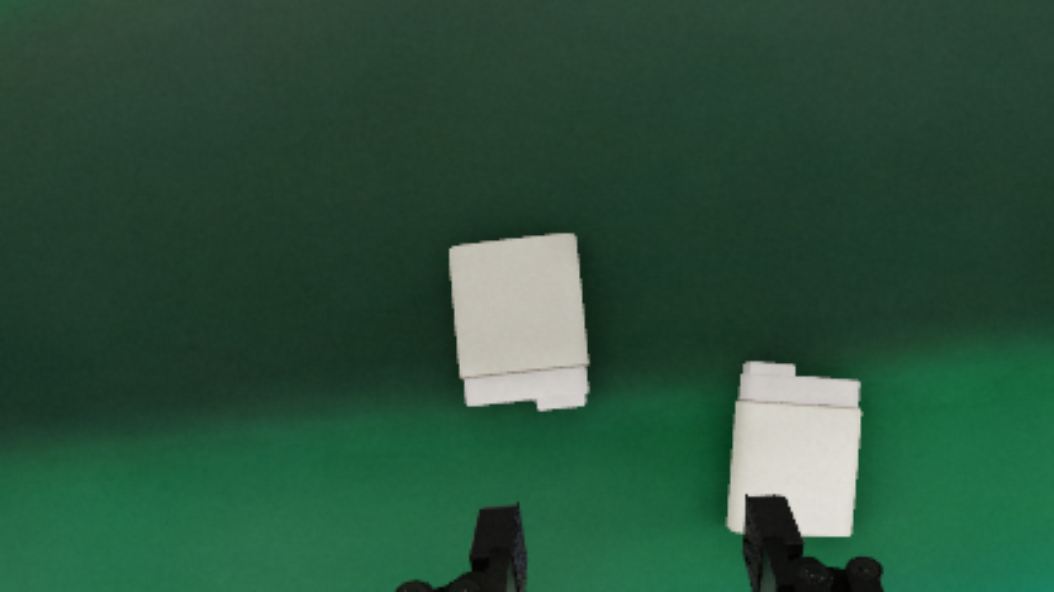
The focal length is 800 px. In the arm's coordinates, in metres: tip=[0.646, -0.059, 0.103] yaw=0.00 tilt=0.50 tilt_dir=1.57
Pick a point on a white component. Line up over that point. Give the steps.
White component: at (518, 277)
Spot straight below the gripper: (622, 480)
Gap right in the picture ≈ -0.030 m
Gap up in the picture ≈ 0.065 m
Picture right, in the arm's axes = (cos(yaw), sin(yaw)) = (cos(0.00), sin(0.00)) = (1.000, 0.000)
Picture up, in the arm's axes = (-sin(yaw), cos(yaw)) = (0.000, 1.000)
Move = gap right * picture right + gap up * picture up = -0.030 * (1.000, 0.000) + 0.065 * (0.000, 1.000) = (-0.030, 0.065) m
Target = tip + move = (0.646, -0.059) + (-0.030, 0.065) = (0.616, 0.006) m
Length of the move = sqrt((-0.030)^2 + 0.065^2) = 0.072 m
Lined up before moving (within 0.02 m)? 0.072 >= 0.02, so no
